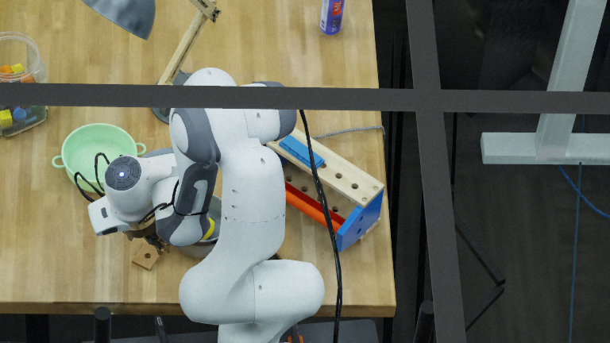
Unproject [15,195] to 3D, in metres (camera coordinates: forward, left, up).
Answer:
(4.479, 0.591, -0.049)

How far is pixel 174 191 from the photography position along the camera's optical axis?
13.051 ft

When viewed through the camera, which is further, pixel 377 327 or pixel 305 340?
pixel 377 327

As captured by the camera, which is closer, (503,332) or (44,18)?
(44,18)

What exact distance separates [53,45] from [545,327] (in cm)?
141.2

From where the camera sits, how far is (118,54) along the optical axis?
186.32 inches

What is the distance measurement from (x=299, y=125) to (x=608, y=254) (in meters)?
1.147

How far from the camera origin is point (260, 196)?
12.128ft

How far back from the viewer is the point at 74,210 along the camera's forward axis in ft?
14.652

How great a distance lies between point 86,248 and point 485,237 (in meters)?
1.368

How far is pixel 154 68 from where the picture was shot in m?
4.715

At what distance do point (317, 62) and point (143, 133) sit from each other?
1.403 ft

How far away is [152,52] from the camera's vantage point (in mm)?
4743

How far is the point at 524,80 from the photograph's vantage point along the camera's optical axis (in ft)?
18.959

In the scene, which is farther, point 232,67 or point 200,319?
point 232,67

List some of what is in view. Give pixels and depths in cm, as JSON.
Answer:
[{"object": "purple bottle", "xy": [331, 14], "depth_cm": 475.3}]

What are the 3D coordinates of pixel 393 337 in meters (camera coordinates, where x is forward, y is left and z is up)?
(5.248, -0.212, -0.396)

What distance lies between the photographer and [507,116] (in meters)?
5.699
